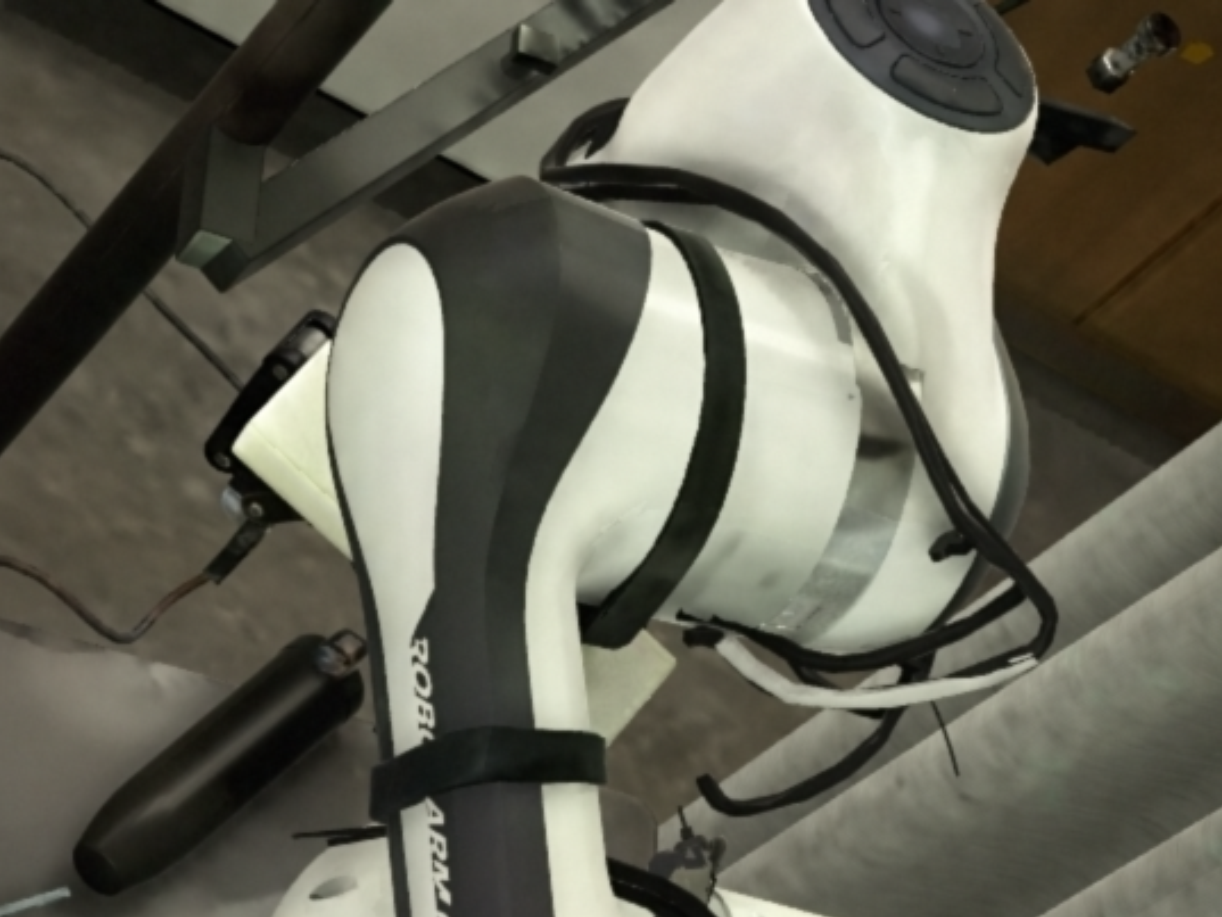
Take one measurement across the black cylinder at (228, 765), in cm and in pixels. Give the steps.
Physical span ≈ 3.9 cm
Opposite edges: (193, 724), (256, 798)
Span in pixels = √((256 - 193)² + (798 - 724)²) = 97 px
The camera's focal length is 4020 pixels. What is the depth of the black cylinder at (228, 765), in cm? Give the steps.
Depth = focal length · physical span / span in pixels = 4020 · 3.9 / 97 = 161.6 cm
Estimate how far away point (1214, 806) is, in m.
2.01
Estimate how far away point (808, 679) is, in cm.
116.9
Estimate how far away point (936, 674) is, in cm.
208.1
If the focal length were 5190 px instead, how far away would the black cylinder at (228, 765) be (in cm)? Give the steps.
Depth = focal length · physical span / span in pixels = 5190 · 3.9 / 97 = 208.7 cm
